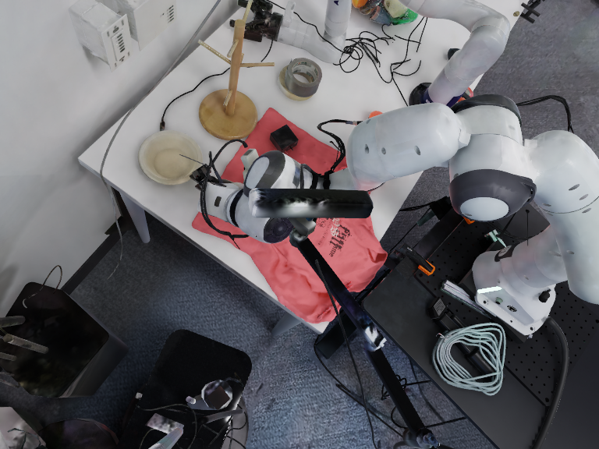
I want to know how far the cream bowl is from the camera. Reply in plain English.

1.2 m or so.

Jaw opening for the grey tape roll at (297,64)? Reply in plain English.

0.1 m, roughly.

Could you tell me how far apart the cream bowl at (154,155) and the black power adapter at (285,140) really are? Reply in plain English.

It comes to 0.4 m.

